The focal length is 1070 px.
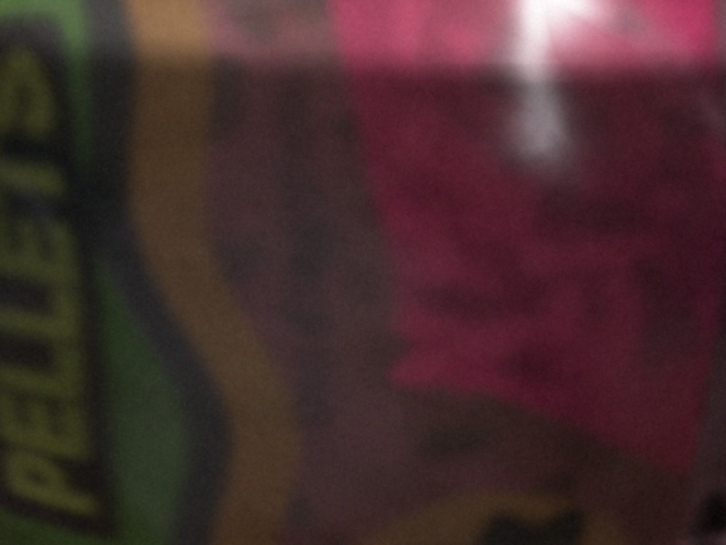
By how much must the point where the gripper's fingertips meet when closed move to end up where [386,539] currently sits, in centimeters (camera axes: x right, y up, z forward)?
(0.6, -2.7, 0.2)

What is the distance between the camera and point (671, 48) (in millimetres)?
76

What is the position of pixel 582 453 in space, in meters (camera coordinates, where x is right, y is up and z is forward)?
(0.018, -0.015, 0.088)

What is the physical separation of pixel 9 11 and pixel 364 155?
0.027 m

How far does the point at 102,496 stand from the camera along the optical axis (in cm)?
9.2

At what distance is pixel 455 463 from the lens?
0.288 ft

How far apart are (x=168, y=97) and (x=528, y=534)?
0.155 feet

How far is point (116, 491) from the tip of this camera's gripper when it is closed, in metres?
0.029

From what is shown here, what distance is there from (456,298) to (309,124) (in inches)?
0.66

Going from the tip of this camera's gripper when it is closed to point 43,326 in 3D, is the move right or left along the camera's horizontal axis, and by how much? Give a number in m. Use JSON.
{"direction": "left", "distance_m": 0.022}

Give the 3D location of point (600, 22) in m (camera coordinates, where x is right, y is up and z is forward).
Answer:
(0.016, 0.017, 0.074)

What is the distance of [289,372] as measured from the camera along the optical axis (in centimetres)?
8.5

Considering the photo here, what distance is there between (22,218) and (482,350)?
0.036 metres

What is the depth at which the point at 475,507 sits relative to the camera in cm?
9.0

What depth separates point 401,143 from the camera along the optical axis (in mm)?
75

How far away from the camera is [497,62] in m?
0.074

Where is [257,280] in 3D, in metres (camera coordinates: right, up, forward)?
(-0.008, -0.001, 0.080)

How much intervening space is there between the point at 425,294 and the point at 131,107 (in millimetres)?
25

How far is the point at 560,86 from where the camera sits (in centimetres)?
7.5

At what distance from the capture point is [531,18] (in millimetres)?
73
